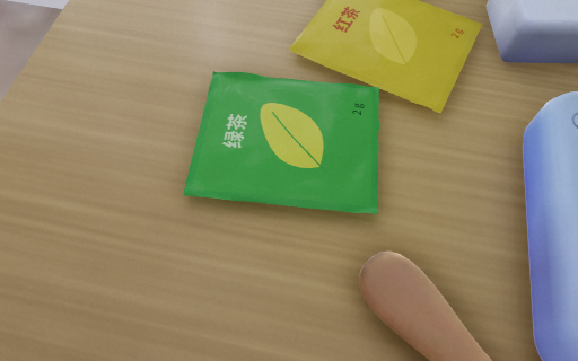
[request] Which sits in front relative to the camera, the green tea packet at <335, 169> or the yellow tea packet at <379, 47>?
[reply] The green tea packet.
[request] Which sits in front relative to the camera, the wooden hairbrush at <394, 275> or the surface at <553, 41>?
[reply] The wooden hairbrush at <394, 275>.
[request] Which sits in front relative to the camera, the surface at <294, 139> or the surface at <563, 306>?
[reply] The surface at <563, 306>.
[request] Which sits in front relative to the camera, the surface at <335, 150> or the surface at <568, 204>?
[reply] The surface at <568, 204>.
